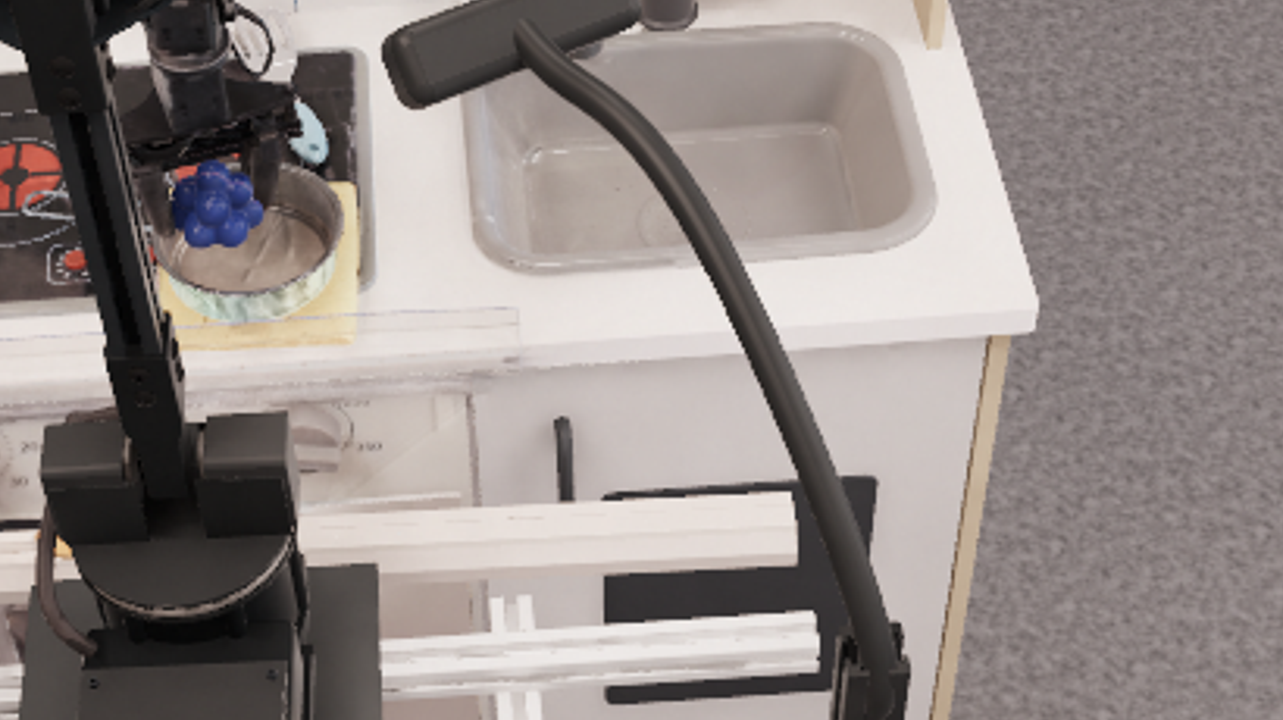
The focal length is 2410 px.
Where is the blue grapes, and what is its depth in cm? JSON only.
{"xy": [233, 214], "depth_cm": 119.4}
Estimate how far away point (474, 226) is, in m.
1.266
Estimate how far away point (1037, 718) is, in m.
1.784
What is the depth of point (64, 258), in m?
1.274
